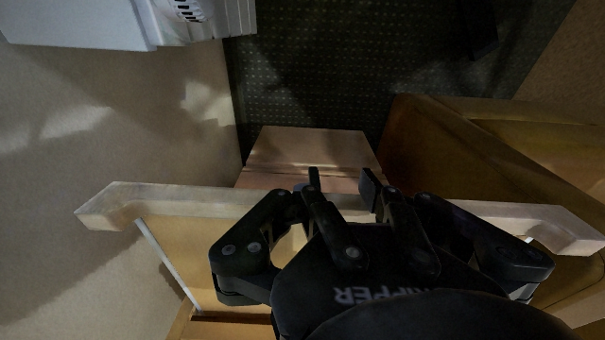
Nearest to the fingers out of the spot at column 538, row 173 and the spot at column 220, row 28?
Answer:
the spot at column 220, row 28
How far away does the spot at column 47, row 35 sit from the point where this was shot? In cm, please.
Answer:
16.7cm
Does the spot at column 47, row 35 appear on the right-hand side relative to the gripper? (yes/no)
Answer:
no
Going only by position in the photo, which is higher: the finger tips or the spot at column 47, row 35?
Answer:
the spot at column 47, row 35
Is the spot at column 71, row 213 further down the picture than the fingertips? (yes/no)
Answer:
yes
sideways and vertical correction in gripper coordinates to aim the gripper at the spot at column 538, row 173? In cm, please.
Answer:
right 34.6cm / down 5.7cm
